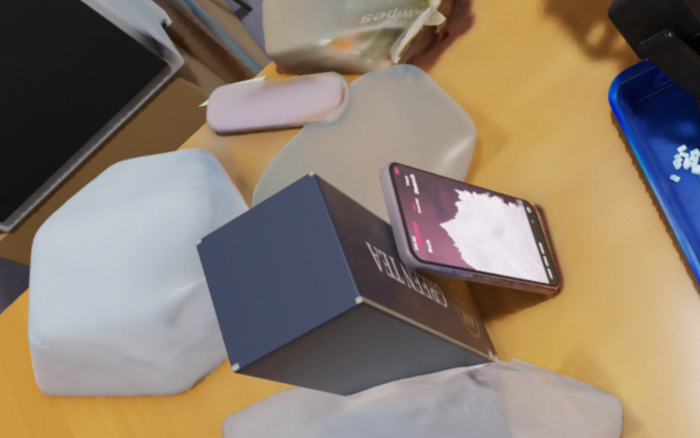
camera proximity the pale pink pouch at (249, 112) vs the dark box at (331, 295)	the dark box
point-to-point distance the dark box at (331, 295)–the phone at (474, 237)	17.0 centimeters
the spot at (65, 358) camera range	71.9 centimeters
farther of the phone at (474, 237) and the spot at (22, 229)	the spot at (22, 229)
